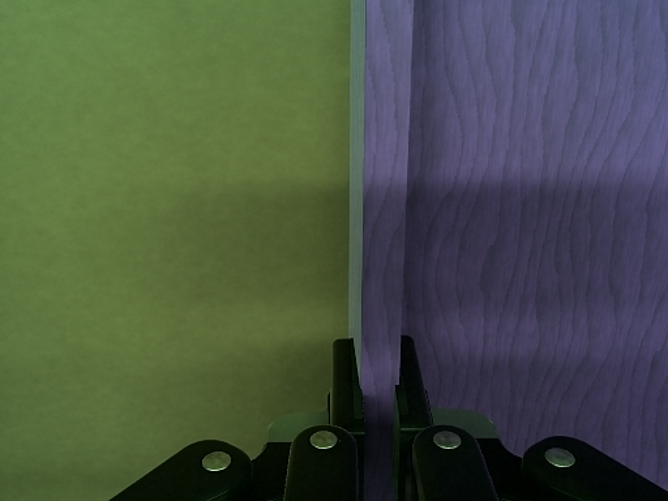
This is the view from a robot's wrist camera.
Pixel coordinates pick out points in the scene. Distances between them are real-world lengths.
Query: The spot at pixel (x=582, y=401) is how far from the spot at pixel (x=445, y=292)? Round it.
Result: 5 cm.
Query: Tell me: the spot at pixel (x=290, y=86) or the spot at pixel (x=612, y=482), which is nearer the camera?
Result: The spot at pixel (x=612, y=482).
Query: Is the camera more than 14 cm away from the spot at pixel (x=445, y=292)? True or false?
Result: True.
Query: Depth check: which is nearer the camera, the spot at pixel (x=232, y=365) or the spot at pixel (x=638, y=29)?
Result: The spot at pixel (x=638, y=29).
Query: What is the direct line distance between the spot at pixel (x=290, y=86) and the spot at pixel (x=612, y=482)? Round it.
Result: 12 cm.
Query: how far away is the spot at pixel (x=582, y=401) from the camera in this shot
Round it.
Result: 19 cm.
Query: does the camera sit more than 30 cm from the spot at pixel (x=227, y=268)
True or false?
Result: False.
